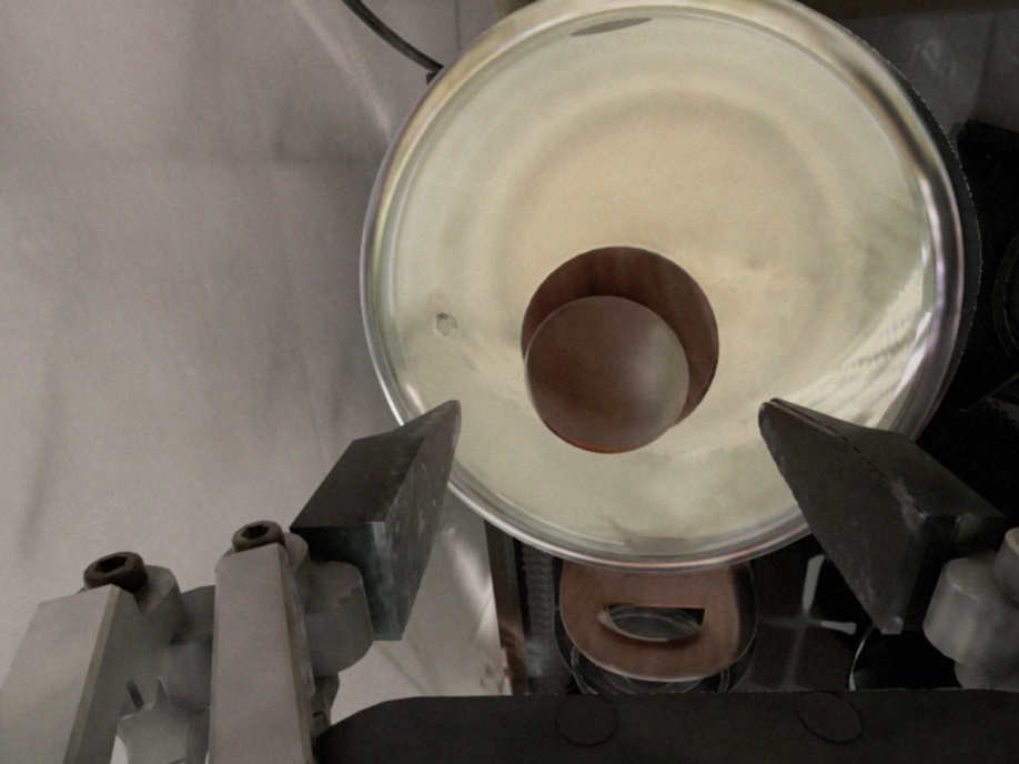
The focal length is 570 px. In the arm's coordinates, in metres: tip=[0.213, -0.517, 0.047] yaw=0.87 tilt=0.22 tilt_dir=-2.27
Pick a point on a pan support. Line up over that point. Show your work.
Pan support: at (998, 370)
Spot straight below the gripper: (619, 380)
Error right in the picture ≈ 0.169 m
Error up in the picture ≈ -0.039 m
Picture right, in the arm's axes = (cos(yaw), sin(yaw)) = (cos(0.87), sin(0.87)) = (0.645, 0.764)
Picture up, in the arm's axes = (-sin(yaw), cos(yaw)) = (-0.764, 0.645)
Move = error right × picture right + error up × picture up = 0.169 × (0.645, 0.764) + (-0.039) × (-0.764, 0.645) = (0.139, 0.104) m
Target = tip + move = (0.213, -0.517) + (0.139, 0.104) = (0.352, -0.413) m
Length of the move = √(0.139² + 0.104²) = 0.174 m
Lined up before the move (within 0.02 m)? 0.174 ≥ 0.02, so no
